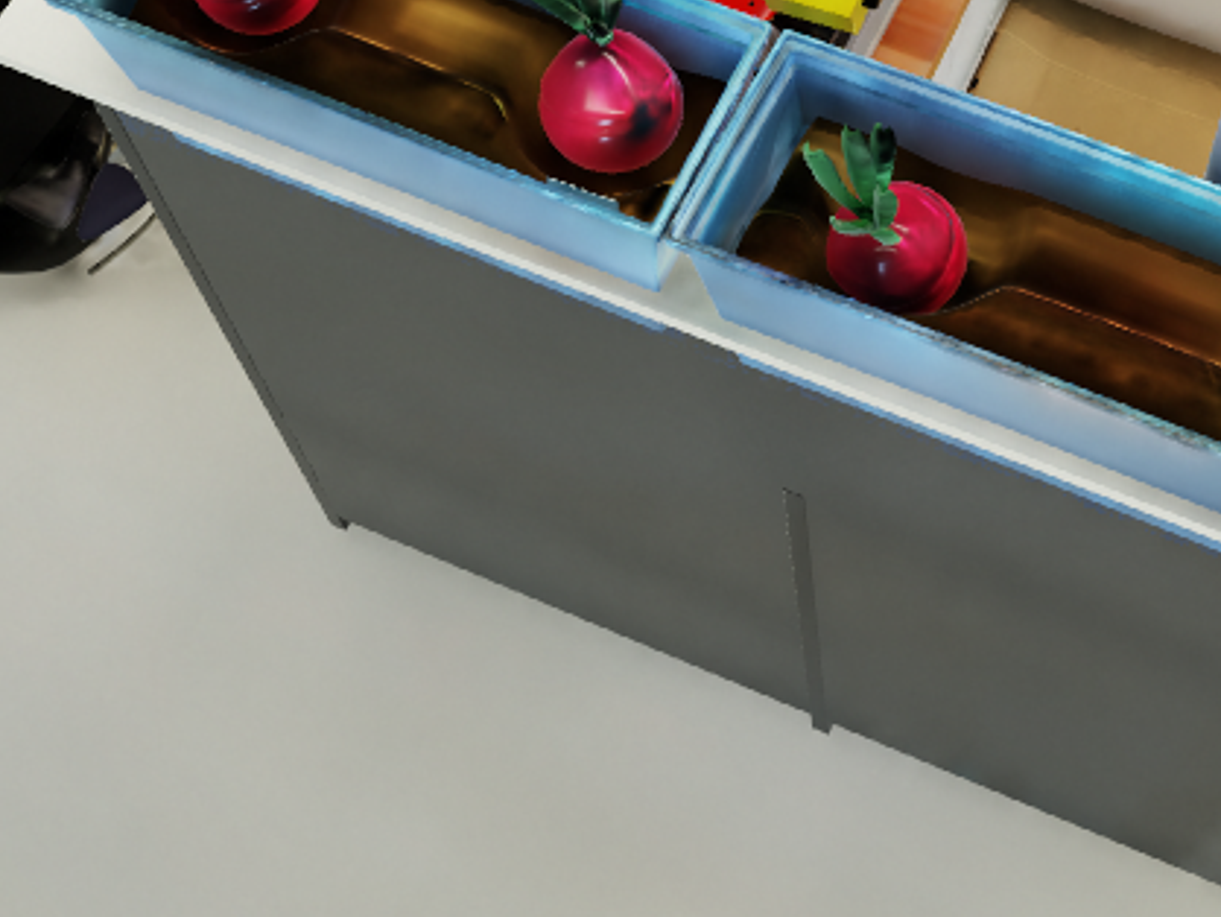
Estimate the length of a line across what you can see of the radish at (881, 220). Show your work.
Physical size ≈ 4.7 cm
Edges: (829, 232), (951, 206)
Size in the image = √((951 - 829)² + (232 - 206)²) = 125 px
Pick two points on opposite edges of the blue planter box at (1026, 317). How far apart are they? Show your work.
Physical size ≈ 11.3 cm
Edges: (988, 419), (1093, 140)
Size in the image = √((1093 - 988)² + (419 - 140)²) = 298 px
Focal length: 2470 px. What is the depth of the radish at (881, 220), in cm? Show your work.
Distance from the camera = focal length · physical size / size in the image = 2470 · 4.7 / 125 = 92.9 cm
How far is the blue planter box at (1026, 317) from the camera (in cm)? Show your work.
Distance from the camera = focal length · physical size / size in the image = 2470 · 11.3 / 298 = 93.7 cm
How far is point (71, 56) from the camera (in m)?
1.023
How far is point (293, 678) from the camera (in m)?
1.584
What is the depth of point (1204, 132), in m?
1.221
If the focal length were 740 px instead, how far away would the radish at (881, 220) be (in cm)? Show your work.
Distance from the camera = focal length · physical size / size in the image = 740 · 4.7 / 125 = 27.8 cm
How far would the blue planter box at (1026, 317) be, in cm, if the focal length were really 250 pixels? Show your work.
Distance from the camera = focal length · physical size / size in the image = 250 · 11.3 / 298 = 9.5 cm
